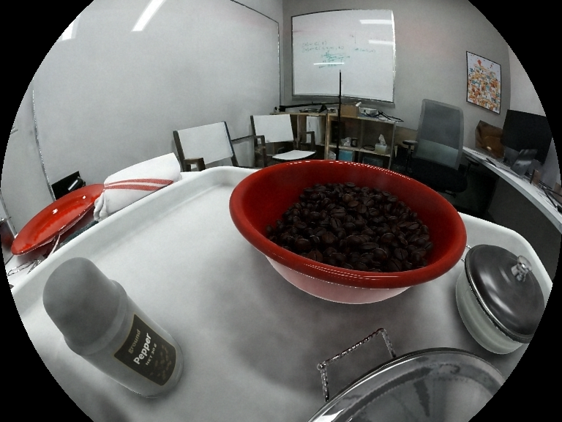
How far is the spot at (x=228, y=120) from the round lidded container at (x=488, y=271) in centimeters? Leave out the unit. 187.5
From where this photo was taken, how far away is the office chair at (x=425, y=164) in centimeters? Leave out the unit. 120.8
Where along the depth axis is the grey cylindrical shaker at (x=85, y=291), counting from the camera in centimeters? Leave out the unit. 3.5
Which would the camera see as farther away: the armchair at (x=294, y=155) or the red plate at (x=61, y=212)? armchair
Who's farther from the camera here, the spot at (x=202, y=75) or the round lidded container at (x=488, y=271)? spot at (x=202, y=75)
depth from camera for the red bowl at (x=259, y=194)
I need it in centimeters. Leave out the unit. 15.3
How far back from the lens is the spot at (x=231, y=335) in centimeters? Leave out the unit. 9.2
